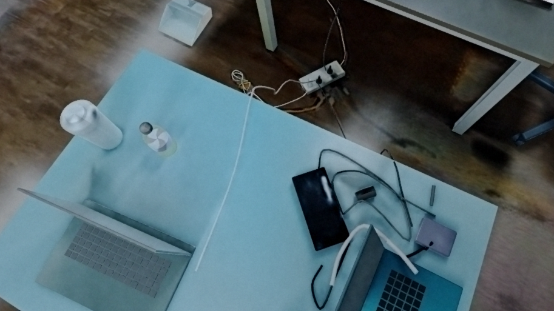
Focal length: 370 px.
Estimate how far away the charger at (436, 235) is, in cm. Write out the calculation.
Physical size ≈ 7.5 cm
Endpoints: (429, 249), (442, 224)
Size in pixels = sqrt((442 - 429)^2 + (249 - 224)^2) = 28 px
Depth = focal length * physical size / size in pixels = 370 * 7.5 / 28 = 99.1 cm
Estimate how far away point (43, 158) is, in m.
1.95
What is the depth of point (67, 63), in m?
2.18
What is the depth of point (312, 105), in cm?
203.0
